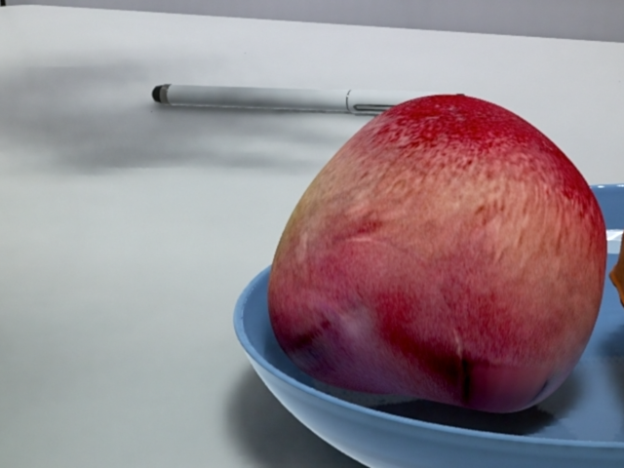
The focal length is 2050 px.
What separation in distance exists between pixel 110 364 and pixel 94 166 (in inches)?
8.98

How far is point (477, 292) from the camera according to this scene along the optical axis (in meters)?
0.45

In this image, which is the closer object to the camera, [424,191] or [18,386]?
[424,191]

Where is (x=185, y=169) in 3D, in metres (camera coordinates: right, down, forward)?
(-0.046, -0.024, 0.749)

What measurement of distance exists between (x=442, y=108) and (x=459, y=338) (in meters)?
0.06

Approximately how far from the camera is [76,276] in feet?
2.05

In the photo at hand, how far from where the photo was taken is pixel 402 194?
0.45 m

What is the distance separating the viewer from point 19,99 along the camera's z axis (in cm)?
88.9

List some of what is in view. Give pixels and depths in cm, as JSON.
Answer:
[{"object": "white pen", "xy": [351, 102], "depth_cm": 82.0}]

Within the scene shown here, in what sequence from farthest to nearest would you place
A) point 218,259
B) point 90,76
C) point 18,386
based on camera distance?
1. point 90,76
2. point 218,259
3. point 18,386

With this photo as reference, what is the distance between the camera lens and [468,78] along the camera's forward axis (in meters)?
0.88

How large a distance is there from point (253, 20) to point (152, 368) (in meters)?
0.53

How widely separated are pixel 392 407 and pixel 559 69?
41.9 cm

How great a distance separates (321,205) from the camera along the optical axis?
0.47 meters

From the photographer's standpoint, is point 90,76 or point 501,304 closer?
point 501,304

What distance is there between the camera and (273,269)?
480mm

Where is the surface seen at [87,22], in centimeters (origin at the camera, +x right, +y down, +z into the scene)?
(-11.8, -11.1, 107.4)

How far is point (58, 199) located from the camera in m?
0.72
